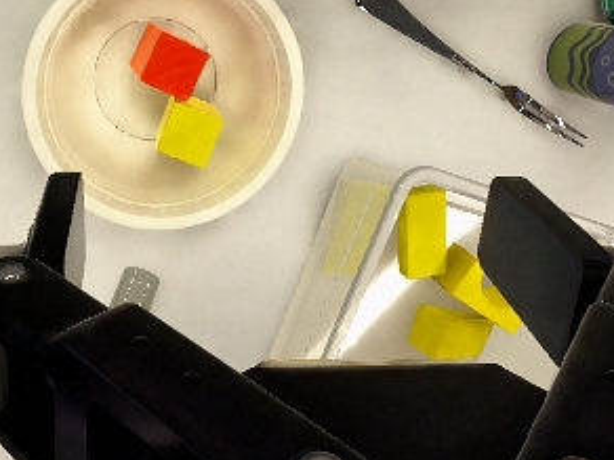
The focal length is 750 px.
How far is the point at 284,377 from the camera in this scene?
98 millimetres

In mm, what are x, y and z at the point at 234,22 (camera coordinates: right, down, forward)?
(-43, -124, 432)

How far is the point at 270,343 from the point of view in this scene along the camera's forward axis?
0.537m

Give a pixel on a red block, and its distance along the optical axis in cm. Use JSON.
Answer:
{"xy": [156, 47], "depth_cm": 37.5}

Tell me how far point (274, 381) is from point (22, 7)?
37.9 cm

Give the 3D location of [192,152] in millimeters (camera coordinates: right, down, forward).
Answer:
(-62, -42, 399)

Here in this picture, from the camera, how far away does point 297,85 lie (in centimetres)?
41.4

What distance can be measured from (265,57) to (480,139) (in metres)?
0.180

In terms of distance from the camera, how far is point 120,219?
1.339ft

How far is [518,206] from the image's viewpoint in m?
0.156

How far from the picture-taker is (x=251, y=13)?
1.320ft

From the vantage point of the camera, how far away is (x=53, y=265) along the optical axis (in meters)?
0.116

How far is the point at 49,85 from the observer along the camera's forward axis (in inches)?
15.44

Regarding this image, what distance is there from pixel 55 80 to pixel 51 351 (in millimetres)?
350

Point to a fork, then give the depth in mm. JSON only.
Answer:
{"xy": [390, 11], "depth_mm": 478}
